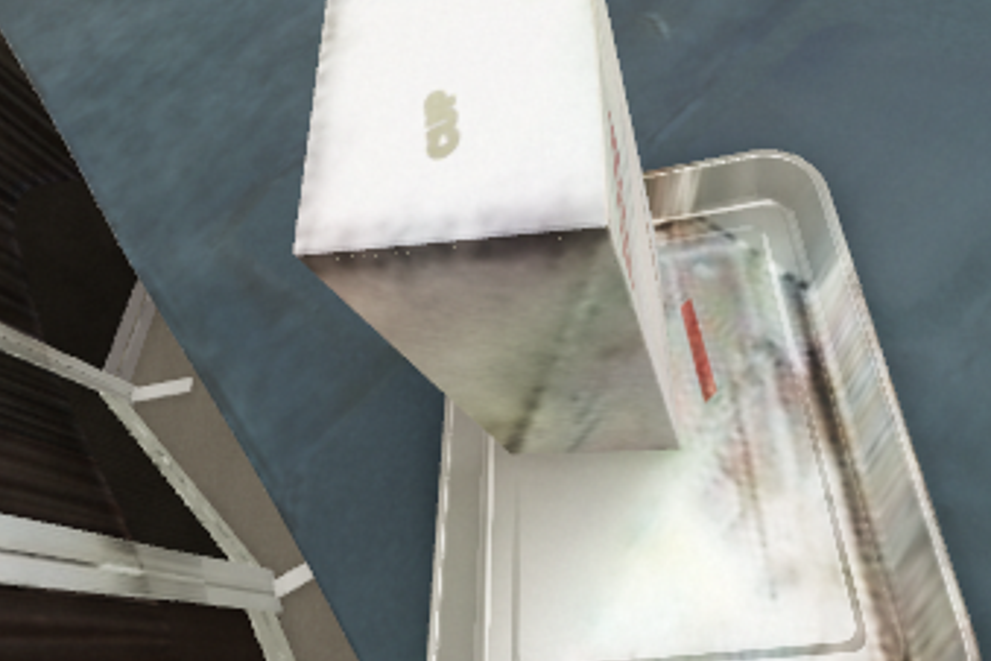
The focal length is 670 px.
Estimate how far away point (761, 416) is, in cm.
29.6
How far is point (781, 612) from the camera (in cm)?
25.9
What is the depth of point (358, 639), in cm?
30.0
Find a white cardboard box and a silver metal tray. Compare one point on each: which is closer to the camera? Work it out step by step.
White cardboard box: at (451, 217), depth ≈ 15.7 cm
Silver metal tray: at (697, 609), depth ≈ 26.7 cm
Compare the depths: 15.7 < 26.7
Closer to the camera: white cardboard box
